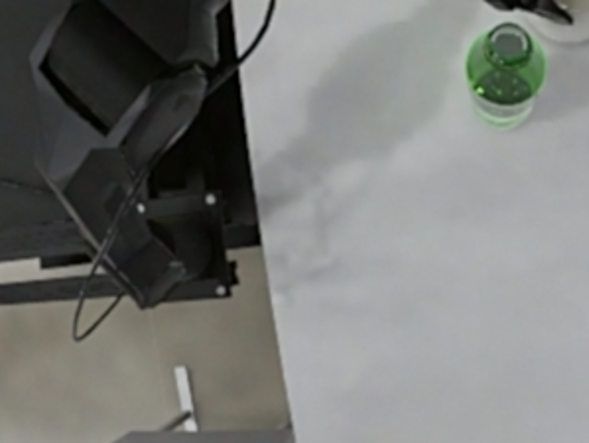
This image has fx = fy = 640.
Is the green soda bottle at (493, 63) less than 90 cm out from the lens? Yes
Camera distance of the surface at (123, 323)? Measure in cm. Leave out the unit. 160.2
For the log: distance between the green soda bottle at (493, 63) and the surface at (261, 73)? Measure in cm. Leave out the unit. 33.4
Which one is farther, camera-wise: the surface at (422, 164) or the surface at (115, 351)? surface at (115, 351)
